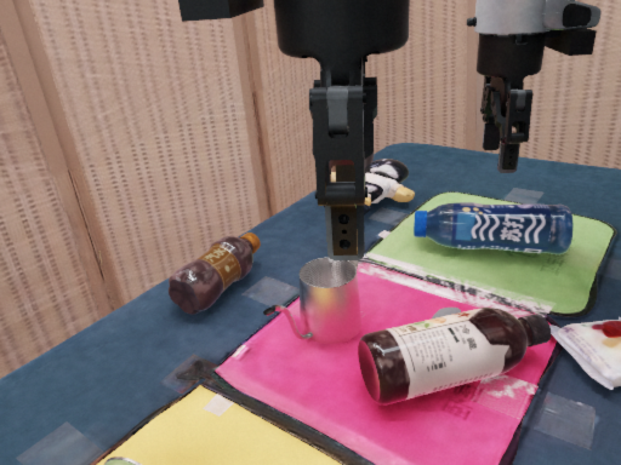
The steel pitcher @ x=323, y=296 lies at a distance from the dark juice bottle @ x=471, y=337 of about 6 inches.
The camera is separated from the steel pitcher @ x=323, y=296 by 21 inches.
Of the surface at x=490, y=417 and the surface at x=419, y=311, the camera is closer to the surface at x=490, y=417.
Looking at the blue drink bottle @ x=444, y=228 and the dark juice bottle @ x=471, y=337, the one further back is the blue drink bottle.
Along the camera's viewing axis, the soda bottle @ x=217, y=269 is 25 inches out.
